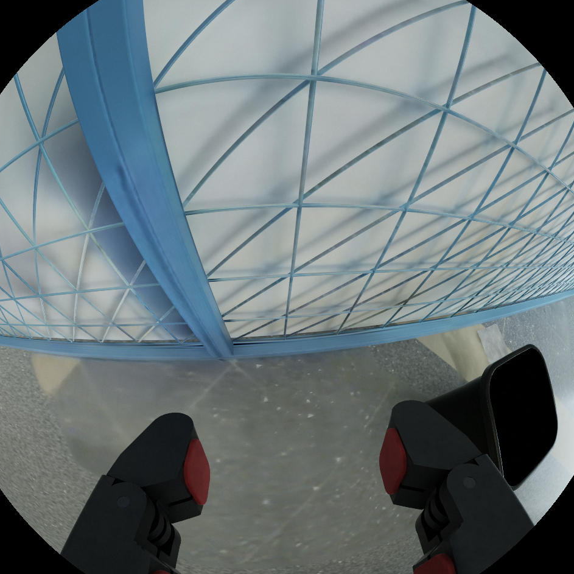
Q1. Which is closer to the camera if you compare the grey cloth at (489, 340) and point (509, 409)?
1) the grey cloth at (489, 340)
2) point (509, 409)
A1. 2) point (509, 409)

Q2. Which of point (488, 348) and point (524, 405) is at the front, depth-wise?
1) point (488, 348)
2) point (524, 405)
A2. 2) point (524, 405)

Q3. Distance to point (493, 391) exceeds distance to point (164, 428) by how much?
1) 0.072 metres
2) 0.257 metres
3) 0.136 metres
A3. 2) 0.257 metres

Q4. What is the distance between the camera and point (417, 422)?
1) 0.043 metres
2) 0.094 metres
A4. 2) 0.094 metres

